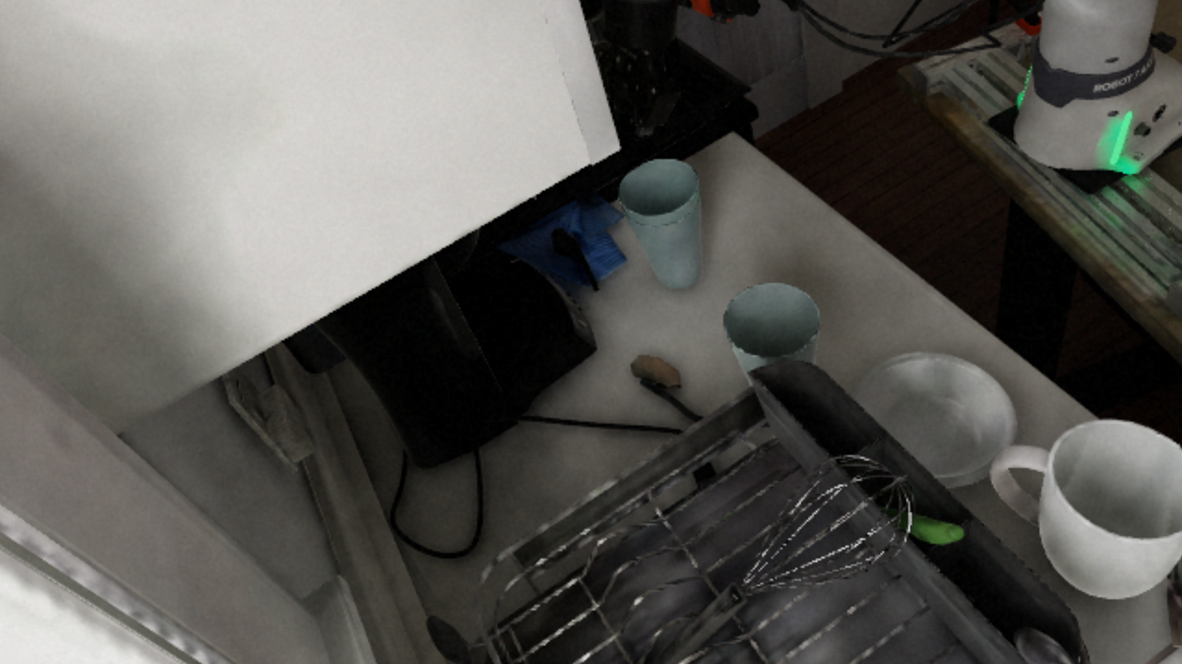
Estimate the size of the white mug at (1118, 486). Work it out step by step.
Actual size ~ 12.3 cm
Endpoints: (1043, 545), (1176, 443)
Size in the image = sqrt((1176 - 1043)**2 + (545 - 443)**2) = 168 px
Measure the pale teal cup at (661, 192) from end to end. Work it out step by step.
Actual size ~ 9.2 cm
Endpoints: (618, 192), (699, 192)
Size in the image = 699 - 618 = 81 px
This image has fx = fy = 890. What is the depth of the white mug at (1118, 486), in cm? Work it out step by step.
Depth = focal length * actual size / size in the image = 890 * 12.3 / 168 = 65.2 cm
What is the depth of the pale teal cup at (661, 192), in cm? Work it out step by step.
Depth = focal length * actual size / size in the image = 890 * 9.2 / 81 = 101.1 cm
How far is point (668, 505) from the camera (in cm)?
86.5
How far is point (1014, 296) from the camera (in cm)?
137.4
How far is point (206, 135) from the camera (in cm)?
40.3
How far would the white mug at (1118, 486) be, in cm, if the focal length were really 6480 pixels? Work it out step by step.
Depth = focal length * actual size / size in the image = 6480 * 12.3 / 168 = 474.4 cm
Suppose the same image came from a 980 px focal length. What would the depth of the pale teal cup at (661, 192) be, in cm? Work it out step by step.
Depth = focal length * actual size / size in the image = 980 * 9.2 / 81 = 111.3 cm
